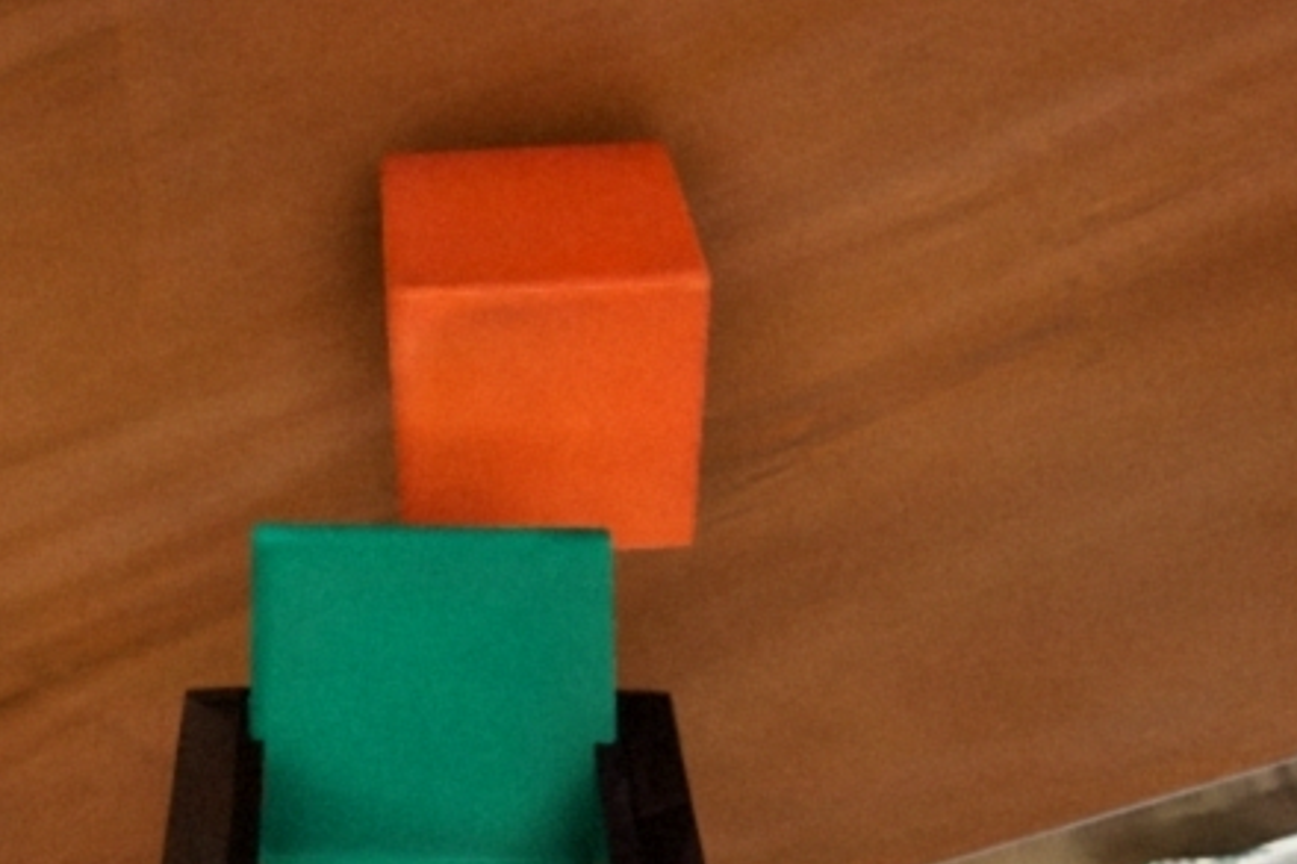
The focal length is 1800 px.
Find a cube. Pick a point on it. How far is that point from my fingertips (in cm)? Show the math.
Where the fingertips would meet: pixel (424, 766), depth ≈ 15.8 cm
Cube: pixel (561, 429), depth ≈ 16.8 cm
Forward = object depth − fingertip depth = 16.8 − 15.8 = 1.0 cm
Right of the fingertips ≈ 1.3 cm
Down from the fingertips ≈ -3.0 cm
Straight-line distance = √(forward² + right² + down²) = √(1.0² + 1.3² + (-3.0)²) = 3.4 cm
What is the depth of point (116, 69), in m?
0.178
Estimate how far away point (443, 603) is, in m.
0.146
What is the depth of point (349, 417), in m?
0.202
